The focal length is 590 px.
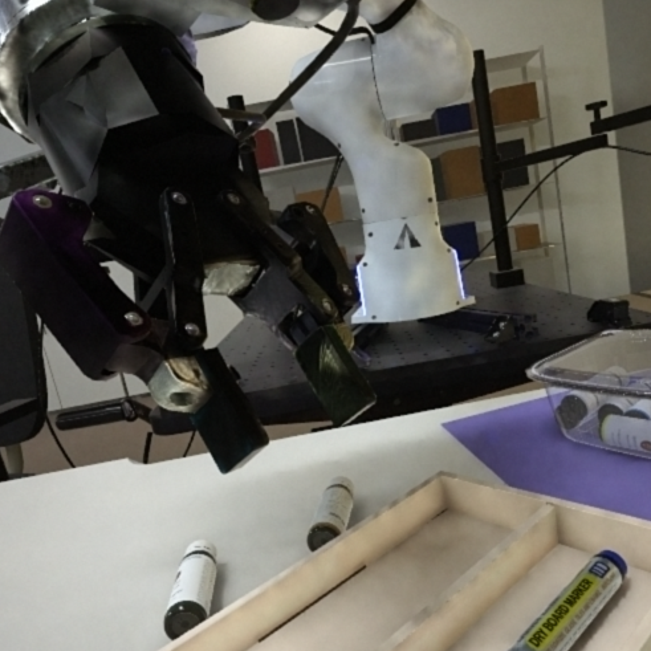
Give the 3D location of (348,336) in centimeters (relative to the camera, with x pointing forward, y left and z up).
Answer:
(25.0, -1.0, -0.5)

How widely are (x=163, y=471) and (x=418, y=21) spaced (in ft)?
2.01

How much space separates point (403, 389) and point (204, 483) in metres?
0.28

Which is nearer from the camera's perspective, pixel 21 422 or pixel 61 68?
pixel 61 68

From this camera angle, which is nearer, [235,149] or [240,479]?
[235,149]

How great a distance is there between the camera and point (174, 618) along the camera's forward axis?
1.096ft

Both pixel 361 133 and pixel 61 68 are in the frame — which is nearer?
pixel 61 68

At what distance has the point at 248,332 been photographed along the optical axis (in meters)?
1.25

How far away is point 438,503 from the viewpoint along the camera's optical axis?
1.347ft

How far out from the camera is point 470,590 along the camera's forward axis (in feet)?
0.96

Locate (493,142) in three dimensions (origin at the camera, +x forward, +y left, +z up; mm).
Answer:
(1212, -350, 379)

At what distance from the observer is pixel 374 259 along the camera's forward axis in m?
0.83

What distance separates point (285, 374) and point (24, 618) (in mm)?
433

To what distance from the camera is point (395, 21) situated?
728mm

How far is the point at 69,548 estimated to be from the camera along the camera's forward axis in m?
0.49

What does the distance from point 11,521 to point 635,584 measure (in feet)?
1.76

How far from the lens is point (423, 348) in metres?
0.80

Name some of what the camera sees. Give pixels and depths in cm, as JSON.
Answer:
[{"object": "small white cylinder", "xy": [199, 573], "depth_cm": 36.7}]
